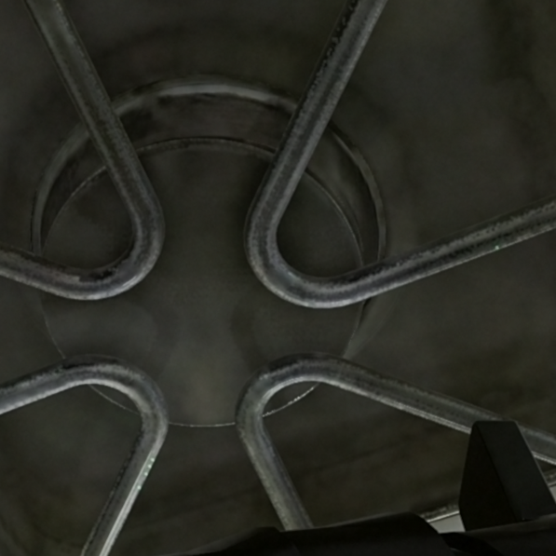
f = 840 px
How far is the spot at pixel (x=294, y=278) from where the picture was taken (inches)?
7.1

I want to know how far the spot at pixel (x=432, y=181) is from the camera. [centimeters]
23.3

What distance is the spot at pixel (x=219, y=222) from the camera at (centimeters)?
19.8

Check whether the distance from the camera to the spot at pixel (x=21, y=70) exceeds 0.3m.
no

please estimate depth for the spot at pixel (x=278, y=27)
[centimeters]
21.0

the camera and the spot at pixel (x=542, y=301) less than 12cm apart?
no

